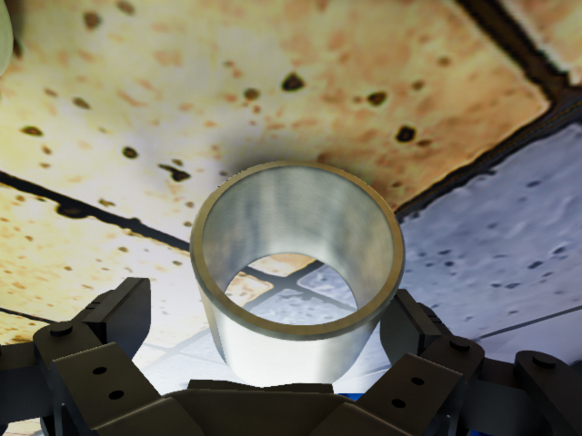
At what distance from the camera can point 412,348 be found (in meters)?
0.12

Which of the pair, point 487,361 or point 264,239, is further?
point 264,239

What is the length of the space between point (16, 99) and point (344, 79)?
0.350 feet

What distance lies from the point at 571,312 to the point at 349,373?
186mm

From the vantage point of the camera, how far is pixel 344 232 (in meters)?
0.17

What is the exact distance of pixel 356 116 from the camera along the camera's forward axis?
0.432 feet

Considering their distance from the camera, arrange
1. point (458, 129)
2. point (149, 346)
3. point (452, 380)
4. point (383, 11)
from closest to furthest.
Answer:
1. point (452, 380)
2. point (383, 11)
3. point (458, 129)
4. point (149, 346)

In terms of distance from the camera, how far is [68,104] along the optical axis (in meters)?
0.13

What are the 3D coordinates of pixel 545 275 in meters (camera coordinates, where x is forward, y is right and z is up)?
(0.210, 0.135, -0.031)

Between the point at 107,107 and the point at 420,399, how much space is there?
12.5 cm

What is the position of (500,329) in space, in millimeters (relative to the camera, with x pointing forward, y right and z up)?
(269, 142, -75)

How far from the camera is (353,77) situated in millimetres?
120

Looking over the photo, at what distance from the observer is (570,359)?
31.2 cm

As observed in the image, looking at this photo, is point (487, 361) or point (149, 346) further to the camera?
point (149, 346)

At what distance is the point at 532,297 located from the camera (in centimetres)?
23.1

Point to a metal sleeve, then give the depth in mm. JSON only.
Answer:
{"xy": [248, 221], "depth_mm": 163}

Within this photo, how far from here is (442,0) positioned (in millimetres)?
102

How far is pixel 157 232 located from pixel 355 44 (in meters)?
0.12
